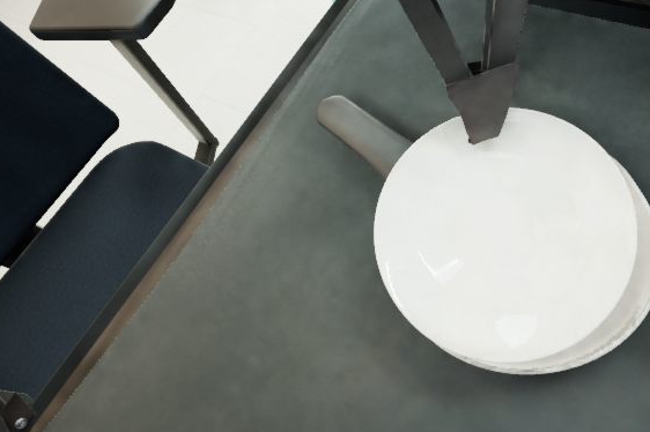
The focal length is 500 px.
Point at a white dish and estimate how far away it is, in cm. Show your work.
Position in the image: (554, 207)
Edge pixels: (375, 257), (635, 215)
Apparent size = √((635 - 375)² + (257 - 215)²) = 263 px
Physical size ≈ 9.8 cm
Depth = focal length · physical size / apparent size = 500 · 9.8 / 263 = 18.6 cm
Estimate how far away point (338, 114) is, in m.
0.289
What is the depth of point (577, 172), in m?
0.192
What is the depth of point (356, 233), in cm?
28.5
